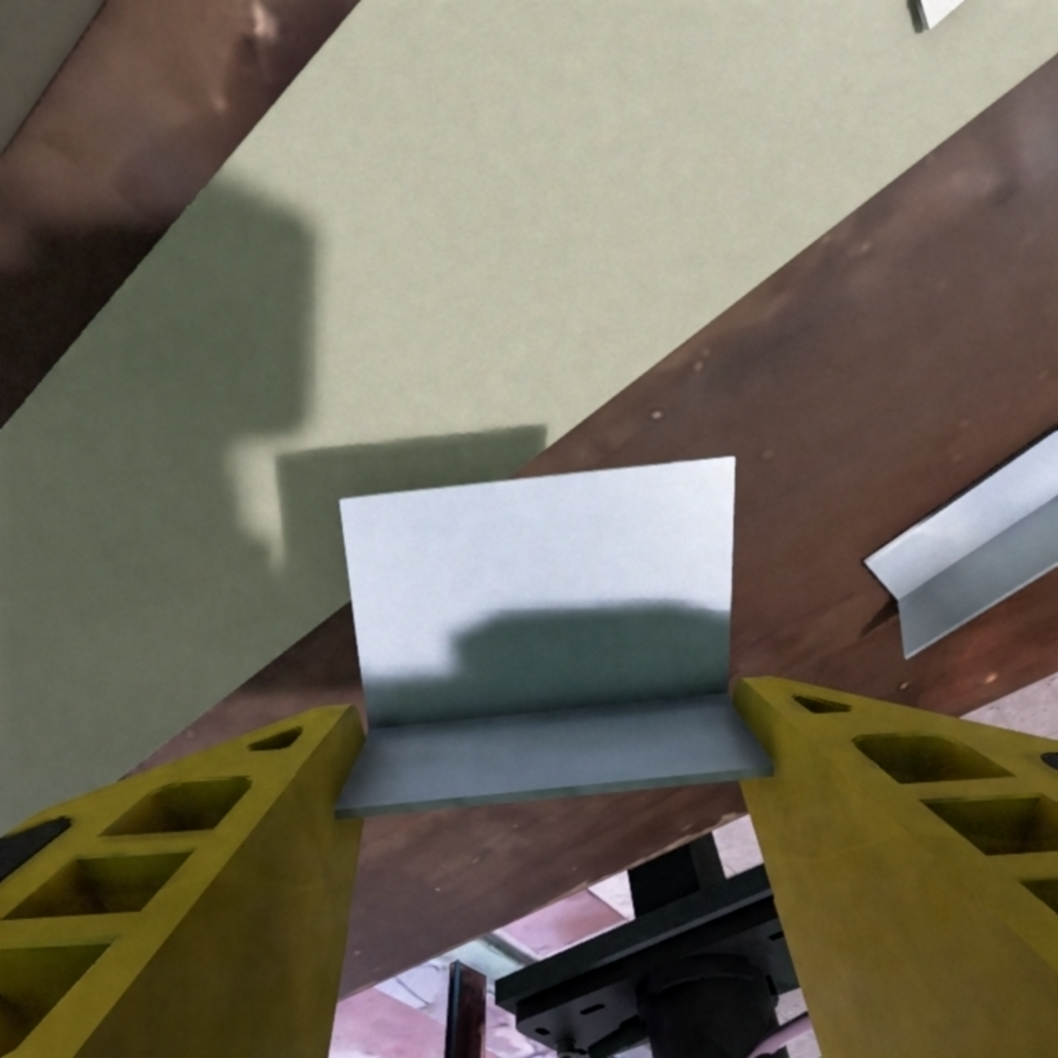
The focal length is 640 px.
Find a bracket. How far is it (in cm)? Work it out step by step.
Position in the image: (616, 597)
Edge pixels: (359, 655), (729, 618)
Size in pixels = √((729 - 359)² + (655 - 618)²) = 372 px
Actual size ≈ 5.5 cm
Depth = focal length × actual size / size in pixels = 640 × 5.5 / 372 = 9.5 cm
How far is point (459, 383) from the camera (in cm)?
12.8
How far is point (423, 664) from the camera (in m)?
0.096
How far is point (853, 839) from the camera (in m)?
0.062
